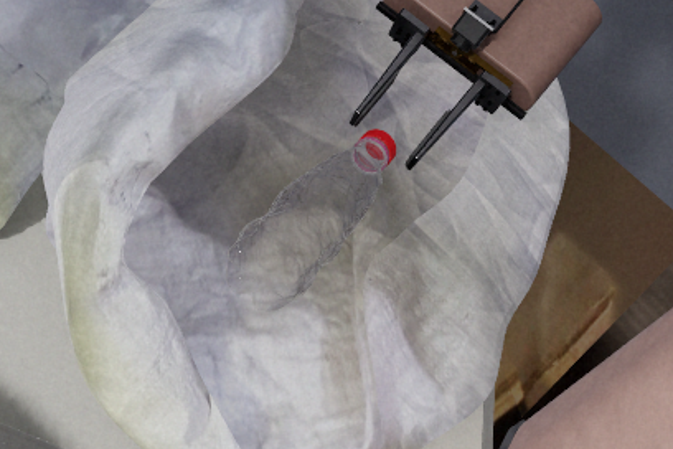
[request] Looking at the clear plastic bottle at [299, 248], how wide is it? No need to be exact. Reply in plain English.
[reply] Just about 6cm.
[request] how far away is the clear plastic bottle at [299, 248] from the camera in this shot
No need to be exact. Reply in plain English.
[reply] The camera is 77cm from the clear plastic bottle at [299, 248].
